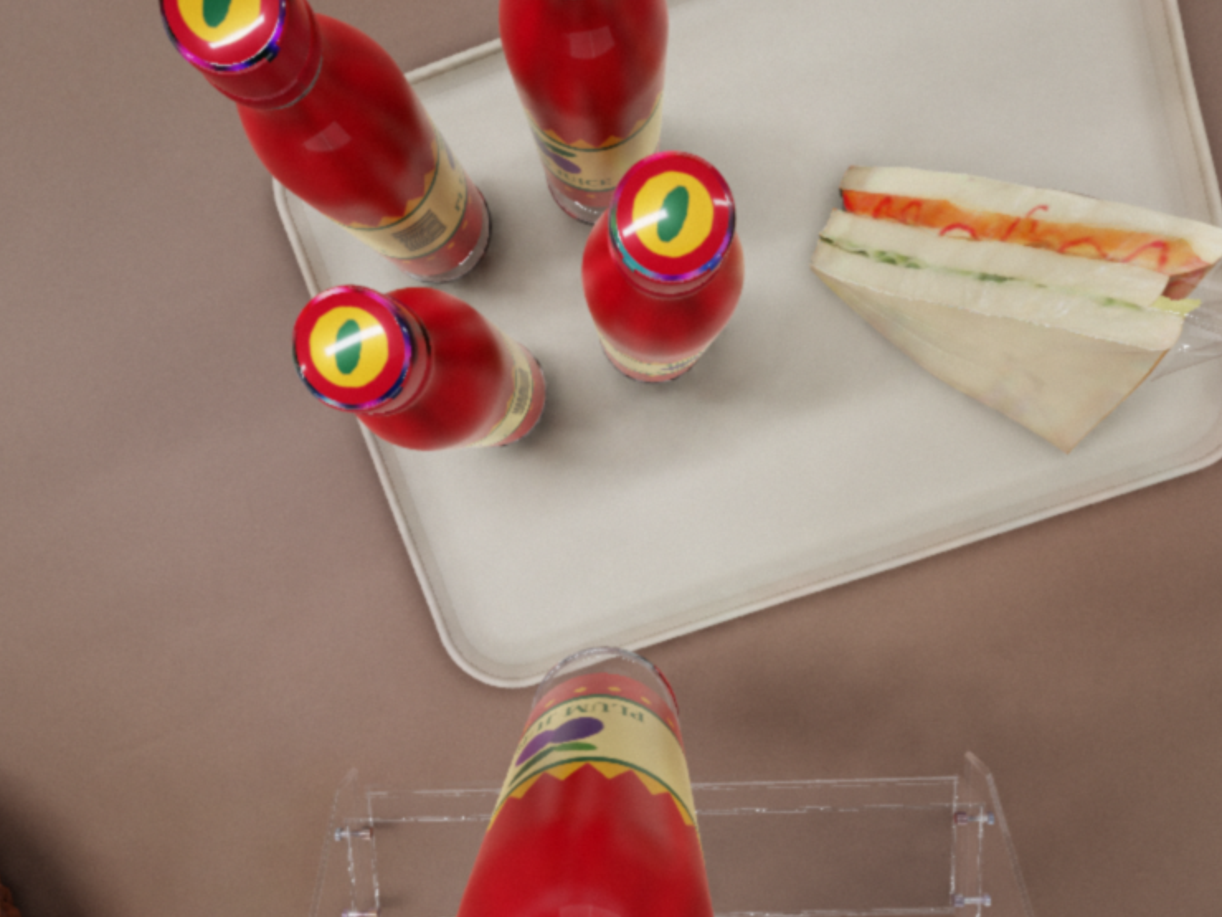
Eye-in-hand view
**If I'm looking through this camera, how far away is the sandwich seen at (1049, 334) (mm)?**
274 mm

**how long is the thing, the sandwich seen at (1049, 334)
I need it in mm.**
155 mm

